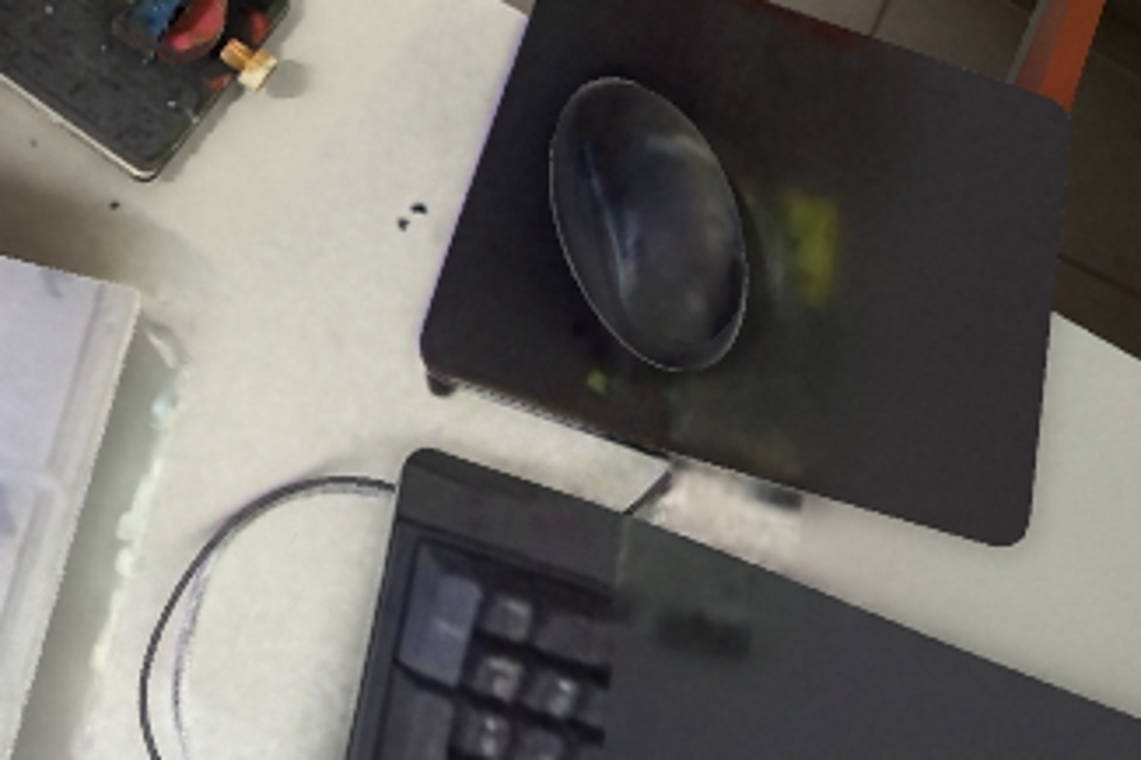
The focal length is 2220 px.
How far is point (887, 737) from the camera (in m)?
0.796
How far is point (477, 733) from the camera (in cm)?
77.5
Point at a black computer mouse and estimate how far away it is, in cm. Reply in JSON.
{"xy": [677, 292], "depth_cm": 80.8}
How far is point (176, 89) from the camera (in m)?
0.821
